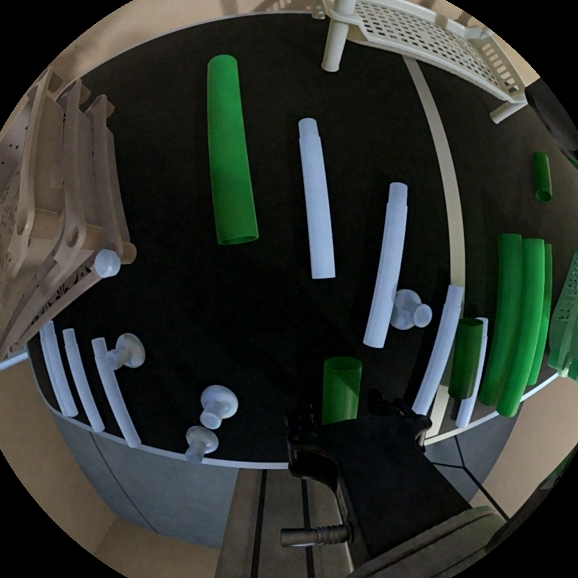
I want to know how far the long green rod located at [508, 336] is from the camera. Report lengths in inches. Answer: approx. 6.3 inches
How far does the long green rod located at [508, 336] sit from the short green rod located at [464, 346] in inches? Answer: approx. 2.9 inches
How far apart, point to point, are the short green tube located at [338, 379] and the white rod located at [395, 239] in inches? Answer: approx. 4.5 inches
Along the viewing direction, how far away is the point at [52, 337] in inches? Answer: approx. 6.8 inches
Checking: how far is the white rod located at [395, 239] from my camera right now in inches? Answer: approx. 6.3 inches
What's the camera's distance to the point at [461, 416] in inches? Answer: approx. 7.2 inches
